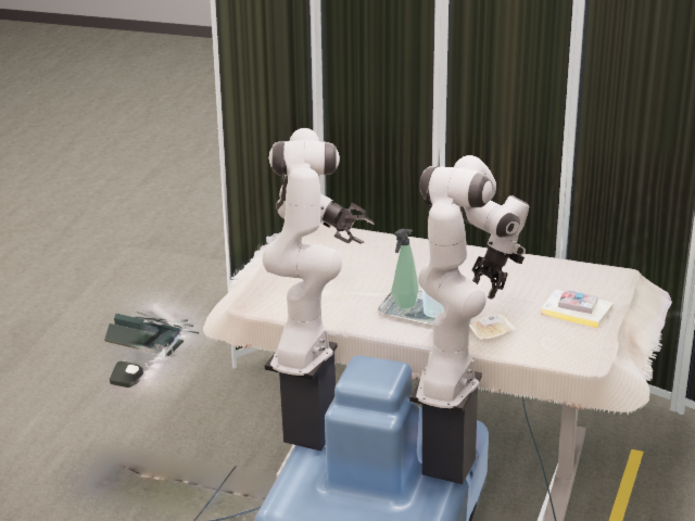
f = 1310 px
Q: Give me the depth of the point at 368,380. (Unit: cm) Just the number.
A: 411
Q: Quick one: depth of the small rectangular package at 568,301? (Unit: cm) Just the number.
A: 445
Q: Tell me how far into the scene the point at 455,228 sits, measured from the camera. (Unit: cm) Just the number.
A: 380
